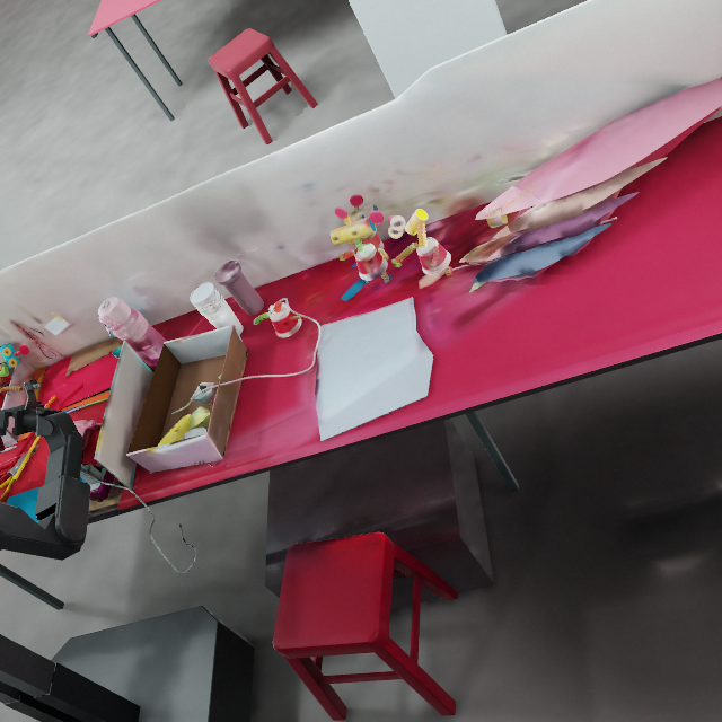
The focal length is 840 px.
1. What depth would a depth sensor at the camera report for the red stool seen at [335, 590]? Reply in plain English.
The image puts the red stool seen at [335, 590] at a depth of 2.05 m.
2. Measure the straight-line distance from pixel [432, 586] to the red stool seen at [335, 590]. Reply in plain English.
From pixel [432, 586] to the red stool seen at [335, 590] it is 0.35 m.
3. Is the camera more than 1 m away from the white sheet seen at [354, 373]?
Yes
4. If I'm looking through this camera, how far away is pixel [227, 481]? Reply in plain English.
Pixel [227, 481] is at a depth of 2.06 m.
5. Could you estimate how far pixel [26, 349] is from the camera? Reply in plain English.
The distance from the camera to pixel [26, 349] is 2.53 m.
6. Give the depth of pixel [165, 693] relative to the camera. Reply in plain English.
Pixel [165, 693] sits 2.33 m from the camera.
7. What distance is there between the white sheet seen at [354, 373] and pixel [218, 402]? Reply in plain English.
distance from the white sheet seen at [354, 373] to pixel [218, 402] is roughly 0.35 m
